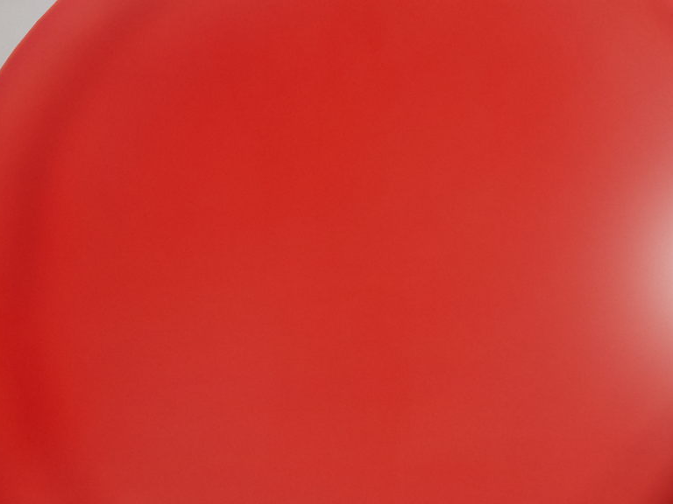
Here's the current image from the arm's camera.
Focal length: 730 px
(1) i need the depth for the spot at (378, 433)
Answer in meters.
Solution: Depth: 0.055 meters.
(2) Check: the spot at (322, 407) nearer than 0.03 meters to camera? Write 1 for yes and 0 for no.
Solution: 0
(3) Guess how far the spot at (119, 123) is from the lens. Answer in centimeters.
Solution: The spot at (119, 123) sits about 6.1 centimeters away.
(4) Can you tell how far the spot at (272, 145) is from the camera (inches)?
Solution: It's roughly 2.3 inches from the lens.
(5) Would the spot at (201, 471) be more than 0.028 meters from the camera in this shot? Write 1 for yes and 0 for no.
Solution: 1
